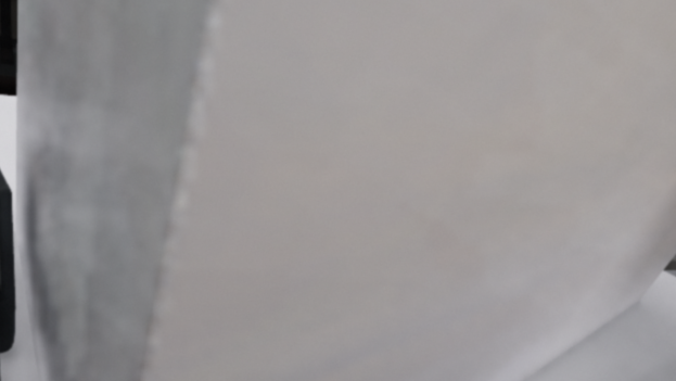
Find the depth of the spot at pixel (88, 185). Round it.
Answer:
9 centimetres
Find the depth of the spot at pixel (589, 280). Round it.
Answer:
25 centimetres
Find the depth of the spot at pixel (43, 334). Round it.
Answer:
17 centimetres
